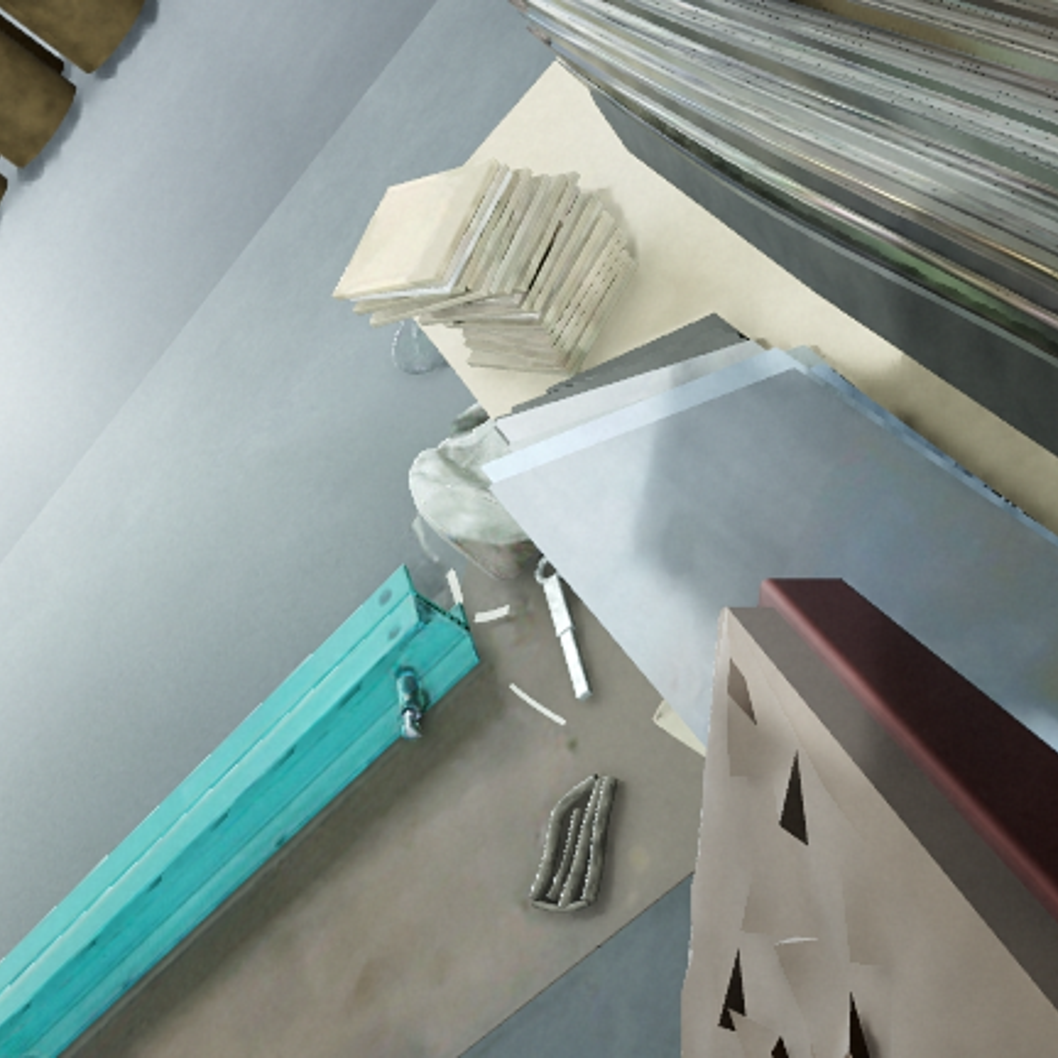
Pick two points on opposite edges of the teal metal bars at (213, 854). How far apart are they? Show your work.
Physical size ≈ 8.5 cm
Endpoints: (181, 820), (241, 883)
Size in the image = √((241 − 181)² + (883 − 820)²) = 87 px
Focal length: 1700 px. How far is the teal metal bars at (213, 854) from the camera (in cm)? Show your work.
Depth = focal length × physical size / size in the image = 1700 × 8.5 / 87 = 166.1 cm
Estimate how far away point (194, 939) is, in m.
1.640
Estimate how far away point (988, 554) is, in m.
0.325
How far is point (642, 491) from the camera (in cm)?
42.2
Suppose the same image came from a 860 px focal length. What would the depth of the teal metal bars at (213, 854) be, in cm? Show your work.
Depth = focal length × physical size / size in the image = 860 × 8.5 / 87 = 84.0 cm
